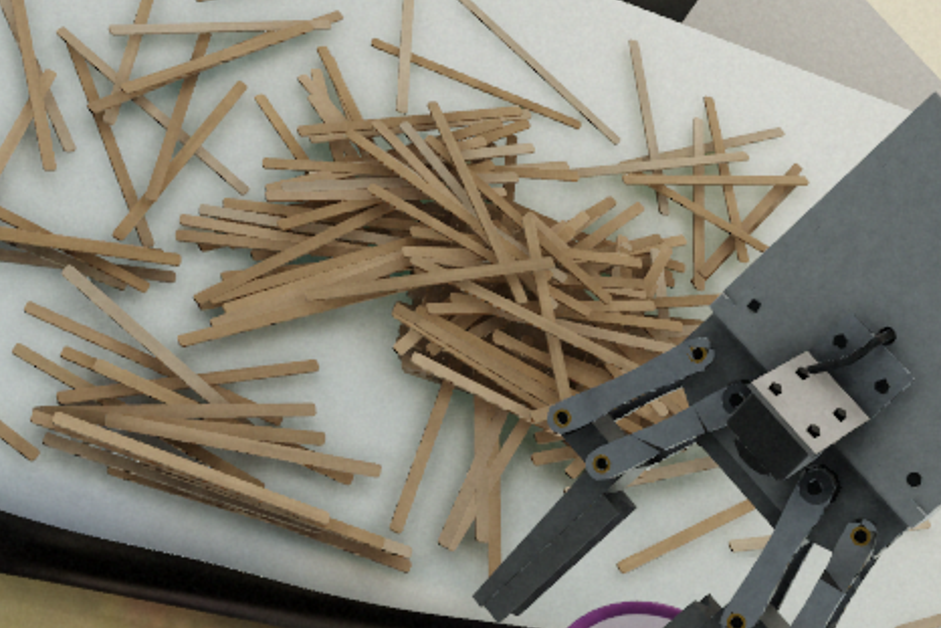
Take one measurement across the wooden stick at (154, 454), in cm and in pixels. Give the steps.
True size ~ 10.8 cm
Endpoints: (52, 416), (328, 519)
Size in the image = sqrt((328 - 52)**2 + (519 - 416)**2) = 295 px
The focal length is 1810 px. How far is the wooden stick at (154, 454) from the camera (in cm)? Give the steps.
Depth = focal length * true size / size in the image = 1810 * 10.8 / 295 = 66.3 cm
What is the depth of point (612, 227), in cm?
82.9
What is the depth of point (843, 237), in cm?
54.2
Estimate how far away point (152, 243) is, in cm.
73.3
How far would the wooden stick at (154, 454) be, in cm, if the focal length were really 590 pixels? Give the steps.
Depth = focal length * true size / size in the image = 590 * 10.8 / 295 = 21.6 cm
